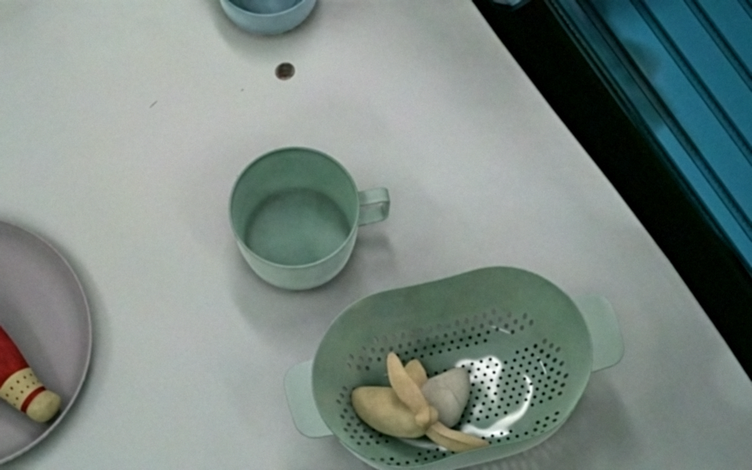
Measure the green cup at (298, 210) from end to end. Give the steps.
Actual span ≈ 13.0 cm
Edges: (247, 164), (349, 256)
Span in pixels = √((349 - 247)² + (256 - 164)²) = 137 px
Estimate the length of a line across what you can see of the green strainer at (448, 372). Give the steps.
Actual span ≈ 31.3 cm
Edges: (290, 410), (620, 331)
Span in pixels = √((620 - 290)² + (410 - 331)²) = 339 px
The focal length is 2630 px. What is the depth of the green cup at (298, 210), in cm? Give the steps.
Distance = focal length × actual span / span in pixels = 2630 × 13.0 / 137 = 249.6 cm
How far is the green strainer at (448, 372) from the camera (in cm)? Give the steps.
Distance = focal length × actual span / span in pixels = 2630 × 31.3 / 339 = 242.8 cm
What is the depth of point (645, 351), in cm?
251.8
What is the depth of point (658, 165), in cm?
266.3
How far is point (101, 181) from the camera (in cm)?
259.2
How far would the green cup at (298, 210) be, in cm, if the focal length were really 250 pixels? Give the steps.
Distance = focal length × actual span / span in pixels = 250 × 13.0 / 137 = 23.7 cm
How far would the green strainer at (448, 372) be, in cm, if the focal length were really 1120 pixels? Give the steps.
Distance = focal length × actual span / span in pixels = 1120 × 31.3 / 339 = 103.4 cm
